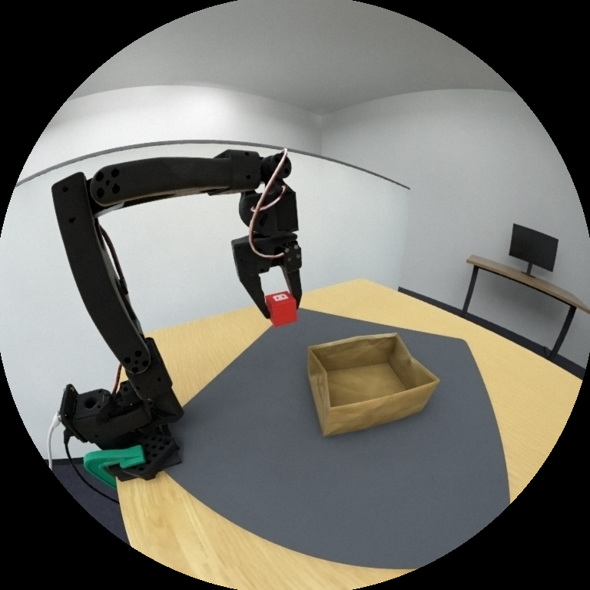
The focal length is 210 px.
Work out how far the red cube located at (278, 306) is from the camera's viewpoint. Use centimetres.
Roughly 23.1 cm from the viewpoint.

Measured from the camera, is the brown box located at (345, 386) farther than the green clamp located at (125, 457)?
Yes.

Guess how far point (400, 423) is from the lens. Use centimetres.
I'd say 18.2 cm.

